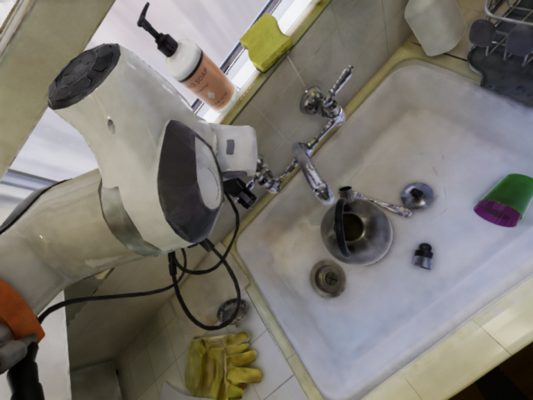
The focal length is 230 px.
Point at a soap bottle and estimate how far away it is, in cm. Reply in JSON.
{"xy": [220, 87], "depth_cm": 42.1}
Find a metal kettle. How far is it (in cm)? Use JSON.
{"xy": [354, 237], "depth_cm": 70.1}
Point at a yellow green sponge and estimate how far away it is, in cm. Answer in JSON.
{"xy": [266, 48], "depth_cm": 41.9}
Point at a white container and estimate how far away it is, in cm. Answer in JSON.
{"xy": [442, 19], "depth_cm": 46.5}
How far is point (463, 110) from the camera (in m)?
0.564
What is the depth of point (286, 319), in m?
0.614
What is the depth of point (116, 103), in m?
0.166
